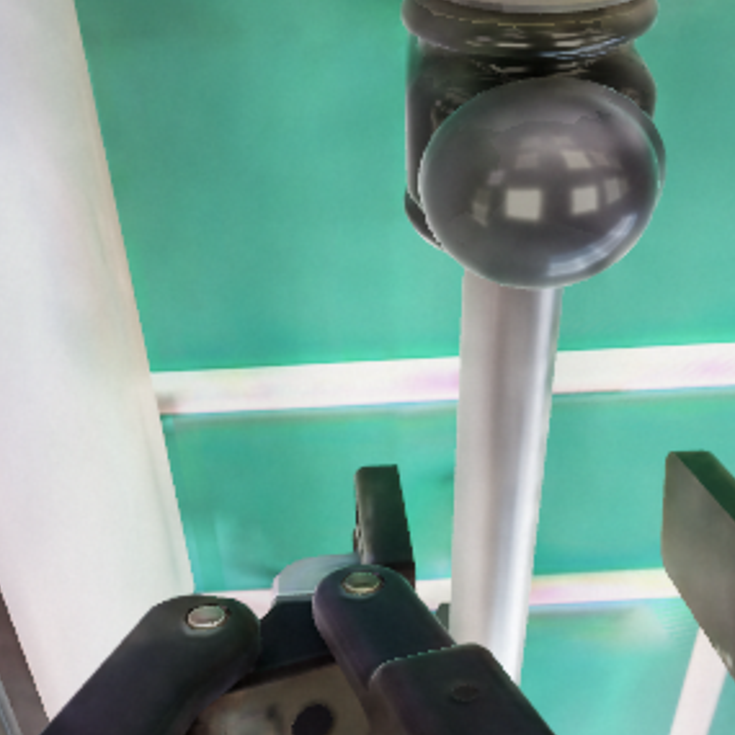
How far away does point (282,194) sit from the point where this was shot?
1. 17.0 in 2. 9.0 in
2
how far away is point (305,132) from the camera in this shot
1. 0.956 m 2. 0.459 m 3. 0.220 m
3
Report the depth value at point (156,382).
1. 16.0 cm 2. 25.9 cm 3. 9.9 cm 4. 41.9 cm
2
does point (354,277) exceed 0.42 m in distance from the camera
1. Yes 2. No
2
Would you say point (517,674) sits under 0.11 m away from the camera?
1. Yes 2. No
2
